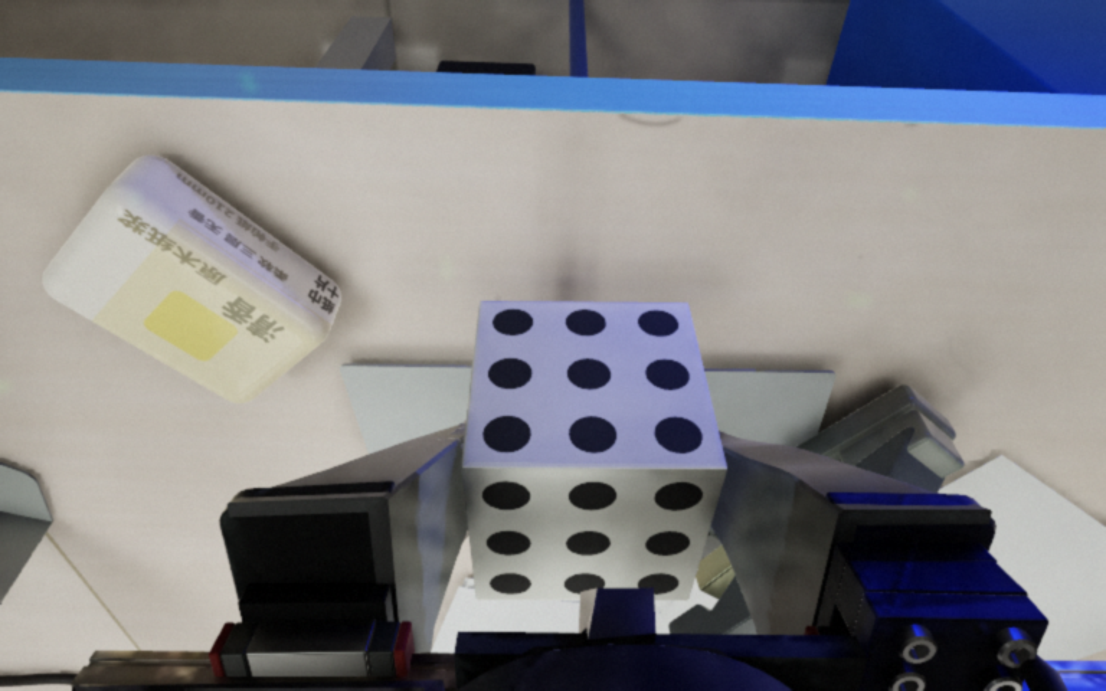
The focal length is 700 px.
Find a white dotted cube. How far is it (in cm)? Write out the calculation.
Location: (586, 484)
Edges: (462, 450), (722, 450)
Size in the image = 722 - 462 = 260 px
Physical size ≈ 5.6 cm
Depth = focal length × physical size / size in the image = 700 × 5.6 / 260 = 15.1 cm
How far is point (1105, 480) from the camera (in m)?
0.296
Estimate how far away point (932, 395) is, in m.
0.264
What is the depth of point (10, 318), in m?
0.246
